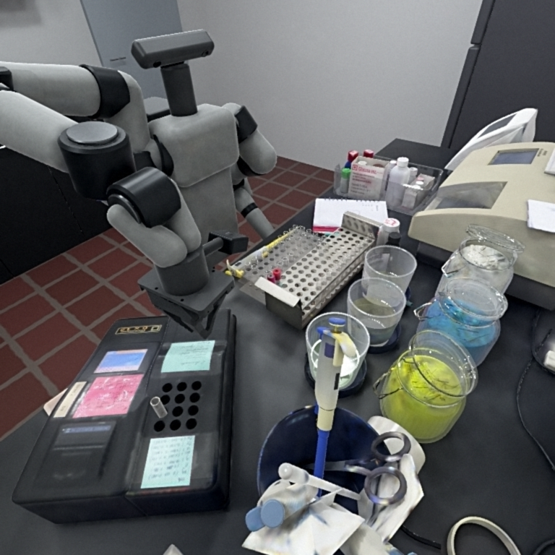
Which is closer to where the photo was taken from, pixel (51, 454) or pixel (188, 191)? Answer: Pixel (51, 454)
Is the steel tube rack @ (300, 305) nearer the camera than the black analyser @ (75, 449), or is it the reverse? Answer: The black analyser
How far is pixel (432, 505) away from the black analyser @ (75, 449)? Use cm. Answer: 46.5cm
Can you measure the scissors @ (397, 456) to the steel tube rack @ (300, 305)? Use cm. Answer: 31.7cm
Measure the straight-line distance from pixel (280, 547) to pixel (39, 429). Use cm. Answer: 47.4cm
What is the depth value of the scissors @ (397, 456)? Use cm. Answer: 33.4cm
